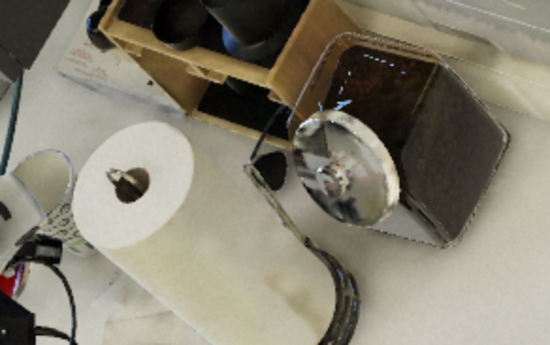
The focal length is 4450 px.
I want to know how far the black round container at <191, 25> is from the camera.
[1] 8.2 ft
[2] 15.4 ft
[3] 4.4 ft
[4] 2.4 ft
[2]
What's the straight distance from the paper towel roll at <226, 291> over to the black round container at <191, 25>?
[1] 1.1 ft
[2] 1.6 ft
[1]
What distance is the spot at <85, 302> from the camera at?
[1] 31.4 ft
[2] 15.9 ft
[3] 4.1 ft
[4] 8.0 ft
[2]
What distance is the black cylinder at <242, 10> from the camera at?
[1] 15.0 ft
[2] 28.3 ft
[1]
Measure how far the black cylinder at <242, 10> and the spot at <543, 12> are from each other.
[1] 1.2 ft
[2] 3.3 ft
[3] 2.0 ft
[1]
From where this photo was taken, how far away is the paper towel roll at <226, 291>?
[1] 33.1 ft
[2] 9.8 ft
[3] 22.1 ft
[4] 14.8 ft
[4]
For the log: distance between the spot at <424, 257> and the spot at <23, 325>?
[1] 1.4 ft
[2] 0.4 ft
[3] 0.9 ft
[4] 0.6 ft
[1]
How far from the spot at <25, 136> is the spot at <486, 238>?
[1] 0.7 ft
[2] 1.2 ft
[3] 0.4 ft
[4] 2.1 ft
[4]
